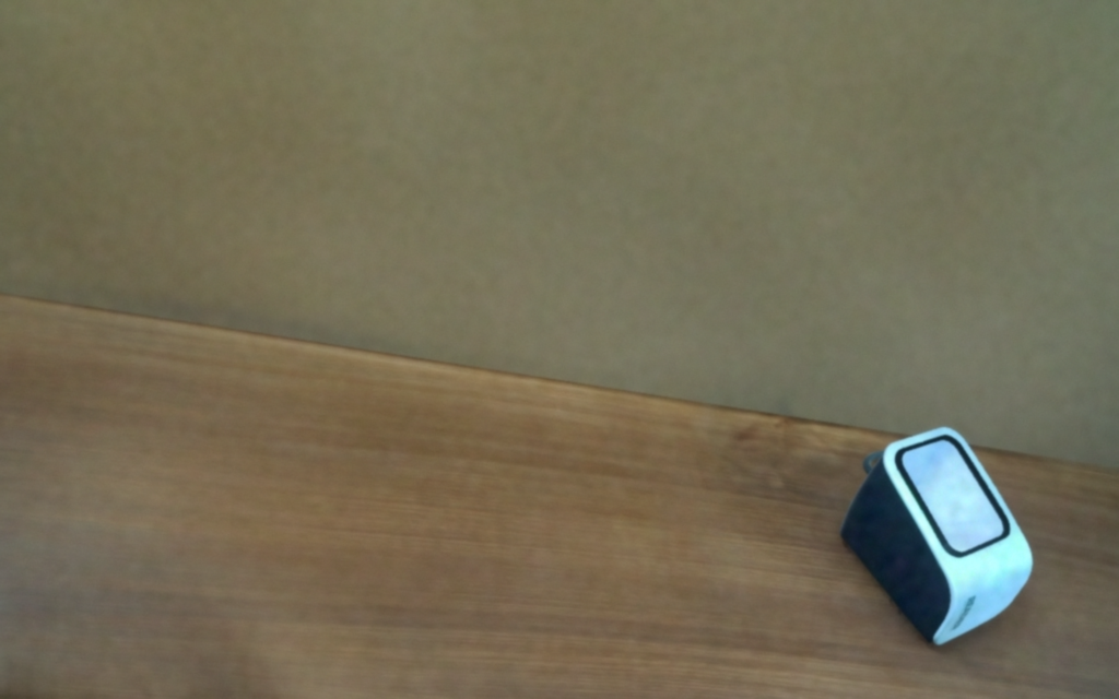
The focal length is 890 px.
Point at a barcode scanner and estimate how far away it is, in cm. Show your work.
Location: (942, 514)
Opposite edges: (878, 458), (1002, 610)
Apparent size = √((1002 - 878)² + (610 - 458)²) = 196 px
Actual size ≈ 14.0 cm
Distance from the camera = focal length × actual size / apparent size = 890 × 14.0 / 196 = 63.6 cm
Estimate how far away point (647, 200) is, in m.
0.624
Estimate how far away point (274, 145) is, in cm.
58.7
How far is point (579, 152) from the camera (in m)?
0.598
